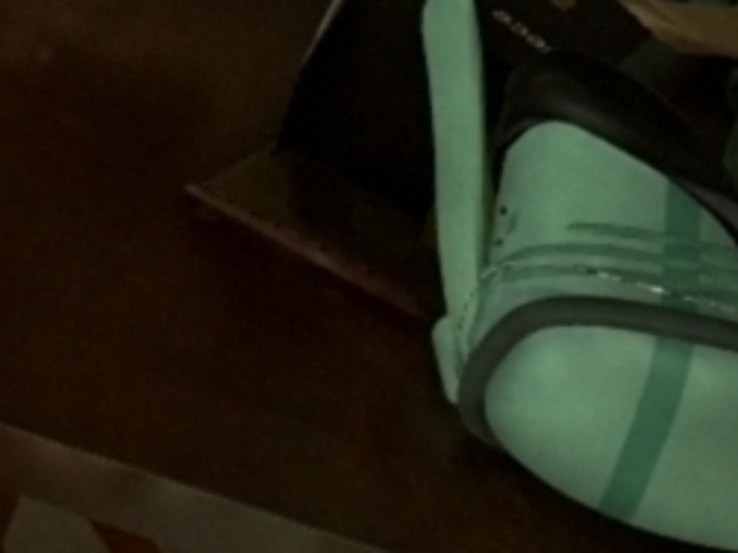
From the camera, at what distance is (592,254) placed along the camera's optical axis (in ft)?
1.555

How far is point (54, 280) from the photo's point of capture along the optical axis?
0.535 metres

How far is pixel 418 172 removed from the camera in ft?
1.987

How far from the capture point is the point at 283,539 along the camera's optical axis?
0.493 metres

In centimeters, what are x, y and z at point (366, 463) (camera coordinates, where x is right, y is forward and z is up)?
(-0.1, 51.7, -5.1)

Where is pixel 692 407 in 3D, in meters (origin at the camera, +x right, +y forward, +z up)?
(0.081, 0.469, -0.033)

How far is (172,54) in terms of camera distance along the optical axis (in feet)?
2.121

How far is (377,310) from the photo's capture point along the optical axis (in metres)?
0.572

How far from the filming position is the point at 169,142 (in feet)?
1.985

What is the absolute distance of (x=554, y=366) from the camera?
476 millimetres

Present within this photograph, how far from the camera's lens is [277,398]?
1.725 feet

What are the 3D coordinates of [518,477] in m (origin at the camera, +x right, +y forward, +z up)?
(0.042, 0.532, -0.057)
